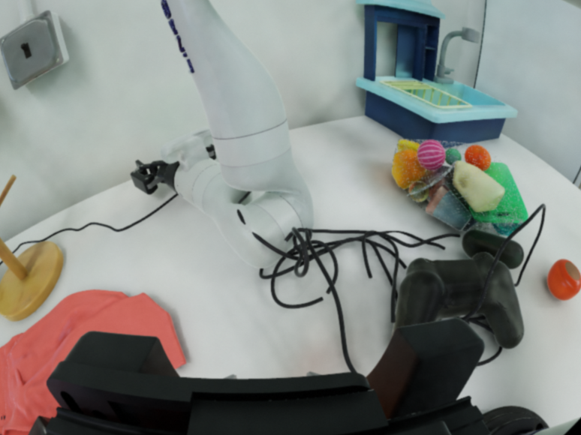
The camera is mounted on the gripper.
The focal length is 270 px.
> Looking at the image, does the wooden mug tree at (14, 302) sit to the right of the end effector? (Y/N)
N
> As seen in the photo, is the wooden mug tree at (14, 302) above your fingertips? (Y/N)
Y
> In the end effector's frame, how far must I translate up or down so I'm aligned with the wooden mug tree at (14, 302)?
Down: 55 mm
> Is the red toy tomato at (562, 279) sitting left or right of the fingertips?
Right
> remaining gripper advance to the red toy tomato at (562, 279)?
49 mm
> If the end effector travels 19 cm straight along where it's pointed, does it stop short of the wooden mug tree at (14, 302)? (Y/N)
N
